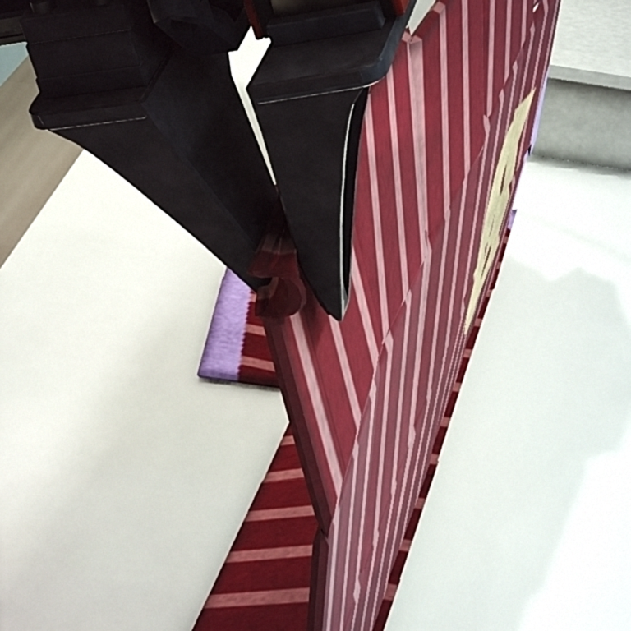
the surface at (486,389) / the surface at (293,407) distance	401 mm.
the surface at (56,515) / the surface at (269,324) distance	337 mm.
the surface at (281,168) / the surface at (207,45) distance	30 mm.
the surface at (56,515) depth from viewpoint	695 mm.
distance from camera to the surface at (293,407)	394 mm.
distance camera to the surface at (281,168)	358 mm.
range to the surface at (486,389)	786 mm.
